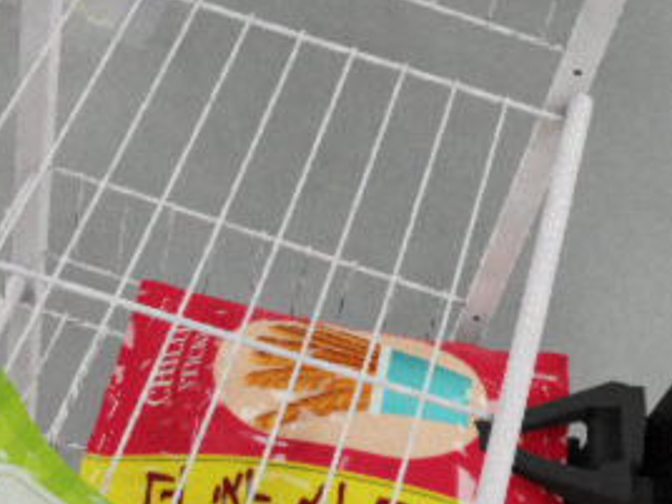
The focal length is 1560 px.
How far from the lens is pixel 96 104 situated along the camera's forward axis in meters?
1.771

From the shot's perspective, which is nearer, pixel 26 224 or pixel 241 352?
pixel 241 352

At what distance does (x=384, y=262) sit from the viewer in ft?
5.607

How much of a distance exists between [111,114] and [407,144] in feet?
1.112

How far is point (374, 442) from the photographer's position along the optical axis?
729 mm

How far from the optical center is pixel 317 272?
1685 millimetres

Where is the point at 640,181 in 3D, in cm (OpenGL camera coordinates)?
(36.7, 8.4, -185.3)

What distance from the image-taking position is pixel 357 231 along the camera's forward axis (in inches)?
68.01

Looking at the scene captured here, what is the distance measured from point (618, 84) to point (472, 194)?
295 millimetres

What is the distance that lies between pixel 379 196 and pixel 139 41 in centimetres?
34.4

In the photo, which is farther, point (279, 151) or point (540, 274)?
point (279, 151)

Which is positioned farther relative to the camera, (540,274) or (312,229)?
(312,229)

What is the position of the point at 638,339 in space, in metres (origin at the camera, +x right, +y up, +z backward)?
(0.333, -0.098, -1.707)

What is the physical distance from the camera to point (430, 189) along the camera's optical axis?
5.855ft

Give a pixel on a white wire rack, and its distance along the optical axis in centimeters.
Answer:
[33, 169], 82.2 centimeters

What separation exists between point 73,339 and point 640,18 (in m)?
0.895

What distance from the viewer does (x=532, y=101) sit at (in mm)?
1902

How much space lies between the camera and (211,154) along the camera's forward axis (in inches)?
69.19
